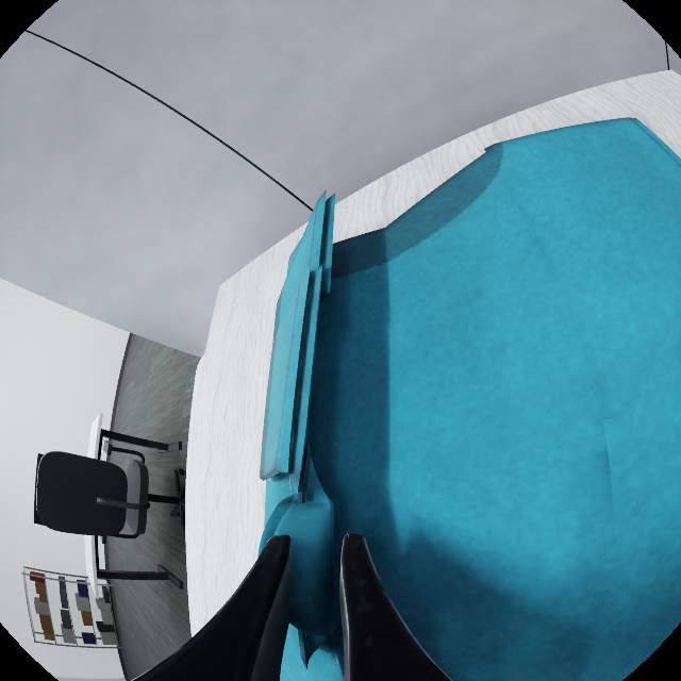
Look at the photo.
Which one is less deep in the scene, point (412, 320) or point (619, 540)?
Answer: point (619, 540)
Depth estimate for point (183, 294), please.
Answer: 372 millimetres
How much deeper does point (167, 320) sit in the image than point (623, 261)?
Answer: 358 millimetres
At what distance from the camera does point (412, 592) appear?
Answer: 81 millimetres
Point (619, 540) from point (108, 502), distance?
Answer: 1926 millimetres
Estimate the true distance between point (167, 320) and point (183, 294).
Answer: 86 millimetres
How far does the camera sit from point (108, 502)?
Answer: 1150 millimetres
